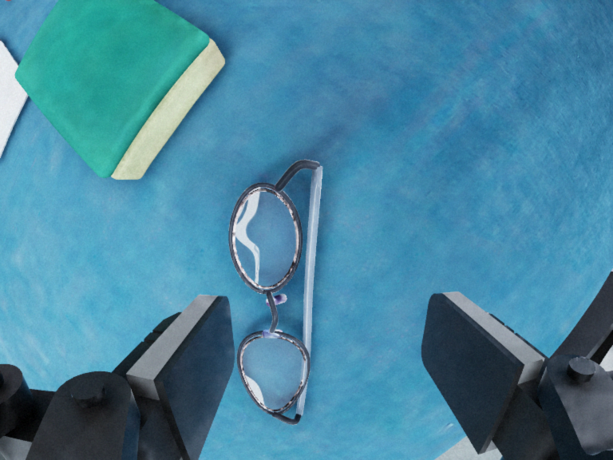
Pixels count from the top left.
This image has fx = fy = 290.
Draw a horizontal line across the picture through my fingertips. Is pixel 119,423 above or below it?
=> Below
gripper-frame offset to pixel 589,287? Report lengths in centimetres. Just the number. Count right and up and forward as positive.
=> 20.1, -2.7, 6.7
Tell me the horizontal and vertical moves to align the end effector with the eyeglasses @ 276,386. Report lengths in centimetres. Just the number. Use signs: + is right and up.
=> -2.2, -6.6
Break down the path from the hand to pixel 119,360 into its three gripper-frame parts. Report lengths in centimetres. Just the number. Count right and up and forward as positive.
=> -12.1, -6.5, 6.3
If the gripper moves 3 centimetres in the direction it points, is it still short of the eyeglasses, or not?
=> Yes
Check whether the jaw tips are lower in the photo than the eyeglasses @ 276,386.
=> No
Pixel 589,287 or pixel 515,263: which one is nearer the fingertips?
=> pixel 515,263
